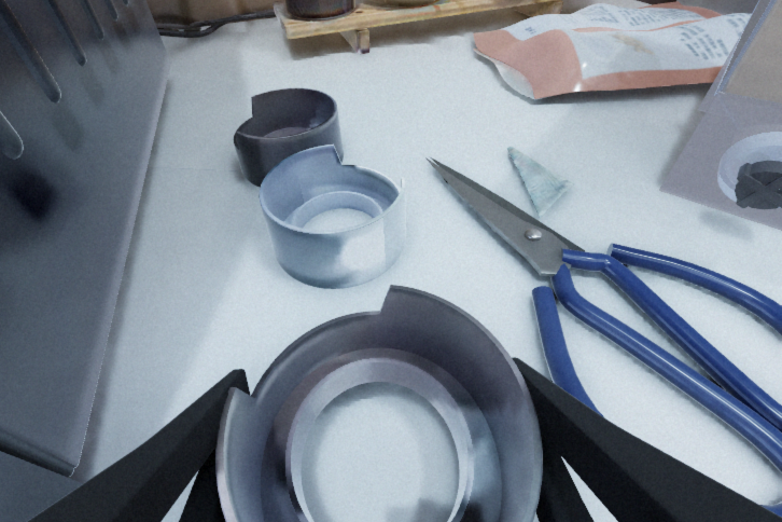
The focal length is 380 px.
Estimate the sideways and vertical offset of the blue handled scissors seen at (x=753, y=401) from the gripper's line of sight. The lateral and vertical move bringing the gripper in line with the blue handled scissors seen at (x=753, y=401) is 5.1 inches right and 1.0 inches down.
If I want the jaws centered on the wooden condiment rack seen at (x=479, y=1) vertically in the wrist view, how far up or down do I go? In the wrist camera image, the vertical offset of the wooden condiment rack from the gripper's pointing line is 5.6 inches up.
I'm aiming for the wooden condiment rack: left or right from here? From the hand's current position, the wooden condiment rack is to the right.
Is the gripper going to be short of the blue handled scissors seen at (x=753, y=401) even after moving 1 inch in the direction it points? nope
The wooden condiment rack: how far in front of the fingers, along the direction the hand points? Only counting the approach direction, the wooden condiment rack is forward of the fingertip plane by 15.8 inches.
